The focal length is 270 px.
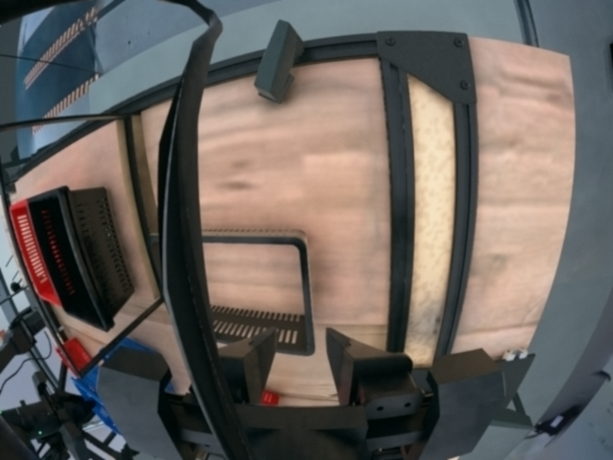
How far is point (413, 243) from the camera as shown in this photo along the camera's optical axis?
0.213 meters

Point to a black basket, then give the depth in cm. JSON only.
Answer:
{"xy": [299, 349], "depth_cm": 22.7}

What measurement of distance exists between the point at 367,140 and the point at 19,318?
89.5 centimetres

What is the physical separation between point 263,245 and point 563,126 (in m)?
0.306

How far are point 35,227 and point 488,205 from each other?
47.6cm

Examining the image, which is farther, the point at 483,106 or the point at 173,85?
the point at 173,85

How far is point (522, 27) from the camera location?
0.584 m

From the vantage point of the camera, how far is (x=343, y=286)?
0.246m

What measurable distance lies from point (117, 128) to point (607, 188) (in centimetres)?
165.6

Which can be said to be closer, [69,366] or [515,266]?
[515,266]

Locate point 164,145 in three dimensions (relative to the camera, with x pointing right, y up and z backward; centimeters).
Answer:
(-2.2, 1.3, -3.6)

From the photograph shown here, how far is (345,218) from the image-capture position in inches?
8.82

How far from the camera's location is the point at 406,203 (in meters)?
0.207

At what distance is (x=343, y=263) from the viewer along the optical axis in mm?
238

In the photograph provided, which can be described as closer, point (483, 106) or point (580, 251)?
point (483, 106)

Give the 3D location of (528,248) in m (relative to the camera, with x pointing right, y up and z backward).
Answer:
(0.208, -0.017, -0.193)

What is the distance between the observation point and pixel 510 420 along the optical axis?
21.2cm

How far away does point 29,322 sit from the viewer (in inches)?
16.61
